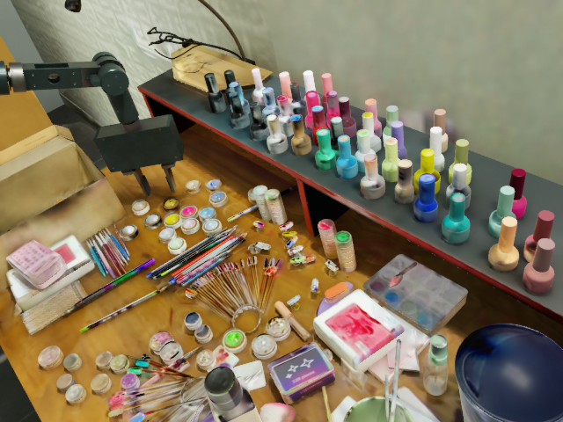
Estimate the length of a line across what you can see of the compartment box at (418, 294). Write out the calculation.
Actual span ~ 13.8 cm
Edge pixels: (380, 269), (453, 317)
Span in pixels = sqrt((453 - 380)**2 + (317 - 269)**2) = 87 px
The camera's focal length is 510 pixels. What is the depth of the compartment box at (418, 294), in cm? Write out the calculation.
Distance = focal length * actual span / span in pixels = 510 * 13.8 / 87 = 80.9 cm
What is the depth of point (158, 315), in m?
0.909
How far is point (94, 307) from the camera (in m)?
0.950
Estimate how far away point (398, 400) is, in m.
0.690
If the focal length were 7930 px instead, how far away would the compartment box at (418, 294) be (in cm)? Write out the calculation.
Distance = focal length * actual span / span in pixels = 7930 * 13.8 / 87 = 1257.9 cm
